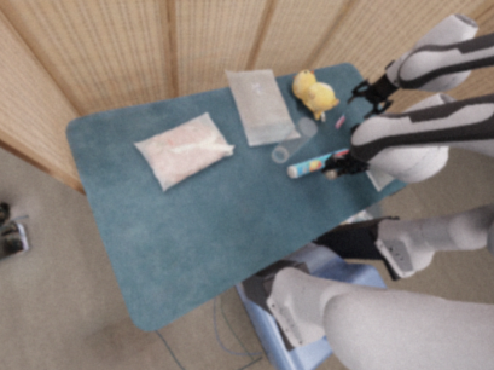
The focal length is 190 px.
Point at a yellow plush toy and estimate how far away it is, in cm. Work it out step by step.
Position in the image: (312, 93)
Edge pixels: (298, 73), (328, 110)
Apparent span = sqrt((328 - 298)^2 + (110 - 73)^2) = 48 px
Actual span: about 20.0 cm
Distance from the camera = focal length * actual span / apparent span = 190 * 20.0 / 48 = 79.2 cm
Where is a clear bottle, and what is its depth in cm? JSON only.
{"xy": [306, 133], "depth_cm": 55.8}
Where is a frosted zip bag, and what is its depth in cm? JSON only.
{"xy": [167, 154], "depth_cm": 61.7}
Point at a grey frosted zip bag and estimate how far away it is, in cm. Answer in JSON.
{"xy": [261, 105], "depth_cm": 76.8}
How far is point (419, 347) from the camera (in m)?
0.21
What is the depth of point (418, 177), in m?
0.39
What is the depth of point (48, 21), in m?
0.60
